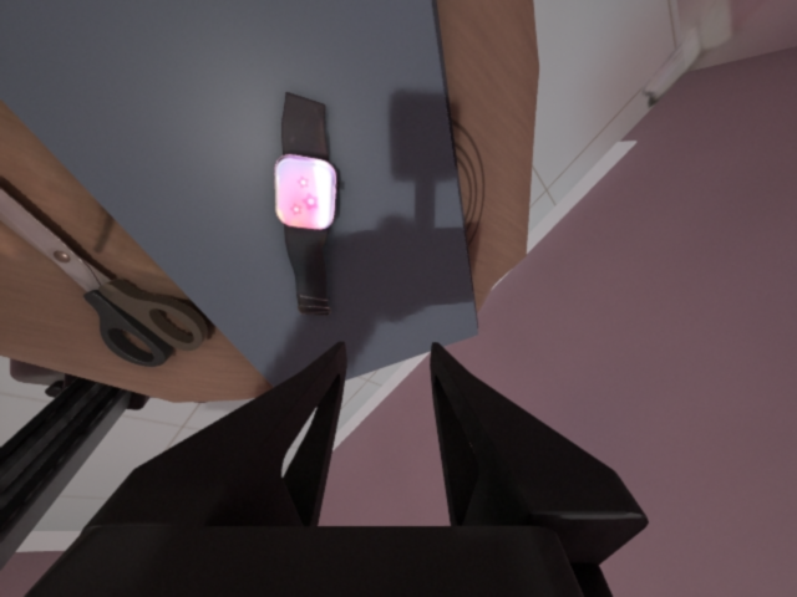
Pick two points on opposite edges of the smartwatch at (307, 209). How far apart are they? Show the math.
True size ≈ 14.8 cm
Edge pixels: (307, 98), (307, 314)
Size in pixels = 314 − 98 = 216 px
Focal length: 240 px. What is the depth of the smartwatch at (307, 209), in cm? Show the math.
Distance = focal length × true size ÷ size in pixels = 240 × 14.8 ÷ 216 = 16.4 cm
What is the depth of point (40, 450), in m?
0.464
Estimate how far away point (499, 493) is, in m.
0.046
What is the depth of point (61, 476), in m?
0.477
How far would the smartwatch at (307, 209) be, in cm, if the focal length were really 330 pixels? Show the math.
Distance = focal length × true size ÷ size in pixels = 330 × 14.8 ÷ 216 = 22.6 cm
